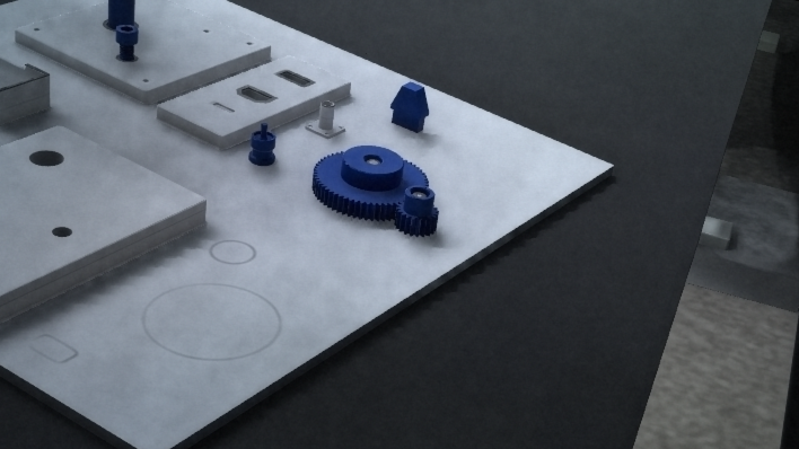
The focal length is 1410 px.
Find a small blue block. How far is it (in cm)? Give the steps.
Location: (413, 117)
Edges: (402, 127), (419, 85)
Span in pixels = √((419 − 402)² + (127 − 85)²) = 45 px
Physical span ≈ 2.8 cm
Distance from the camera = focal length × physical span / span in pixels = 1410 × 2.8 / 45 = 87.7 cm
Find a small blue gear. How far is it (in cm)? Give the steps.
Location: (414, 217)
Edges: (414, 234), (421, 186)
Span in pixels = √((421 − 414)² + (234 − 186)²) = 49 px
Physical span ≈ 2.6 cm
Distance from the camera = focal length × physical span / span in pixels = 1410 × 2.6 / 49 = 74.8 cm
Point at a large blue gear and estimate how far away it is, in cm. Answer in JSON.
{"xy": [358, 183], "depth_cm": 74.5}
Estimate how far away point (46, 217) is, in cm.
66.7
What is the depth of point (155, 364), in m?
0.61
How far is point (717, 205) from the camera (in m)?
2.55
